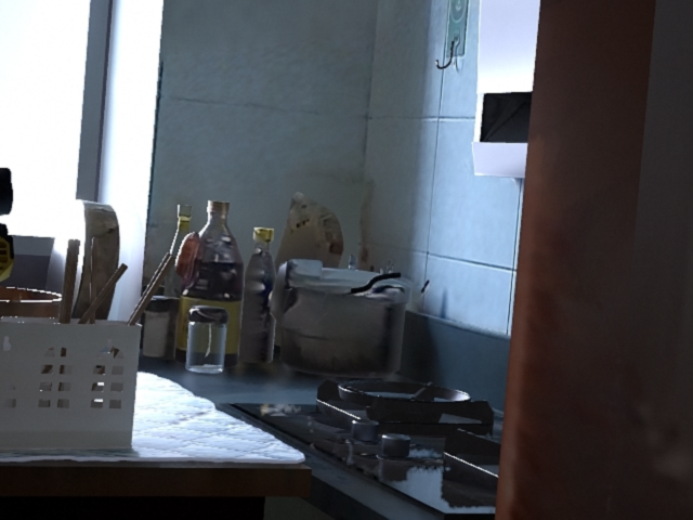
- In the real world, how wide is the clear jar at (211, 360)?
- 0.2 feet
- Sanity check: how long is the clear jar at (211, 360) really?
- 0.4 feet
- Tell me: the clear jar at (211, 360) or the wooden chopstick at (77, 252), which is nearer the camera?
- The wooden chopstick
